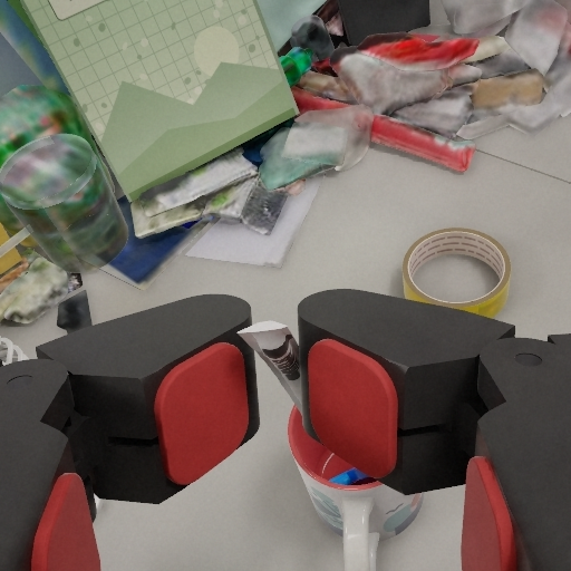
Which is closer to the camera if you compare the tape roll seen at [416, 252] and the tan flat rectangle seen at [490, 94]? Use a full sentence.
Comparing how far the tape roll seen at [416, 252] and the tan flat rectangle seen at [490, 94] are from the camera, the nearer is the tape roll.
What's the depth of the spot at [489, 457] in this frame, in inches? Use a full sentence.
The spot at [489, 457] has a depth from the camera of 4.8in.
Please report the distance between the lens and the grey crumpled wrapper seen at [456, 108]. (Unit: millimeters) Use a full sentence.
The depth of the grey crumpled wrapper seen at [456, 108] is 671mm.
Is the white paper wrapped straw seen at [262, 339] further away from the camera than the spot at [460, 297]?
No
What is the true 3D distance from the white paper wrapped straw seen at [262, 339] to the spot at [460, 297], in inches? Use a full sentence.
The real-world distance between the white paper wrapped straw seen at [262, 339] and the spot at [460, 297] is approximately 16.5in.
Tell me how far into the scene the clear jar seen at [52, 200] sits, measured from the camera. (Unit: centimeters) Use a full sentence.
From the viewpoint of this photo, the clear jar seen at [52, 200] is 57.1cm away.
